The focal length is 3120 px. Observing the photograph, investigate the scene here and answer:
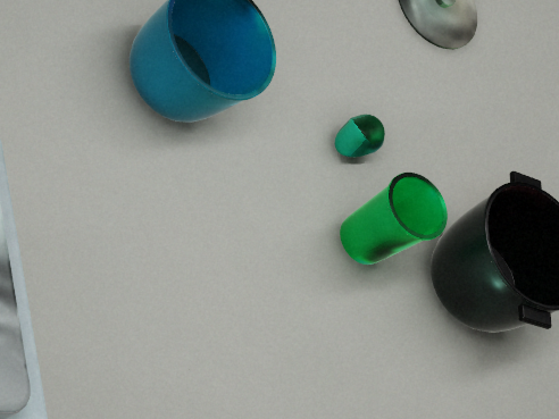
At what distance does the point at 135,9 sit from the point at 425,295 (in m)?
0.35

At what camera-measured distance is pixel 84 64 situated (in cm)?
251.8

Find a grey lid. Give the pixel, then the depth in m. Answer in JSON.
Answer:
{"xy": [442, 16], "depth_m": 2.784}

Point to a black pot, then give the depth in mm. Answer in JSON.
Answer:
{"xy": [526, 282], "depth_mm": 2709}

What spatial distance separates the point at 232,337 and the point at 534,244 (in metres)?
0.34

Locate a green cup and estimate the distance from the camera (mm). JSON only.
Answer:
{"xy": [368, 233], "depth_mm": 2582}

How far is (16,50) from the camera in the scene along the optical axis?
2.48m

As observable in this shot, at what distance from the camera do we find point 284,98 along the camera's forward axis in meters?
2.64

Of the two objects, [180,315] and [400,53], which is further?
[400,53]

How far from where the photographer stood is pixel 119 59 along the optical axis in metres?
2.54

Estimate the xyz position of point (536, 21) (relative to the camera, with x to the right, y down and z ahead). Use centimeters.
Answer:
(23.6, -17.3, 287.1)

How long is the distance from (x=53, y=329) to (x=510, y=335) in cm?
47.6

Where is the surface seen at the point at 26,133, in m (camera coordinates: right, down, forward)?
(-0.199, -0.060, 2.453)

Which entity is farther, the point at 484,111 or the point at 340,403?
the point at 484,111

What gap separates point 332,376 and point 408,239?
130 millimetres

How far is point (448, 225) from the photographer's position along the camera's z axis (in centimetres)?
269.7

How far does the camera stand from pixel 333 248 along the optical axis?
2.60 meters

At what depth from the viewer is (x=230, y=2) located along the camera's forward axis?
2554 mm

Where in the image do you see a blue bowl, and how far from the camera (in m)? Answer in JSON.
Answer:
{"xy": [216, 19], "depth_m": 2.571}

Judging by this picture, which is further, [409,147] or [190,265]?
[409,147]

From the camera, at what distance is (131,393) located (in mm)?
2414

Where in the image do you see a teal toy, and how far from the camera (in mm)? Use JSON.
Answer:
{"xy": [359, 128], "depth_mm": 2630}
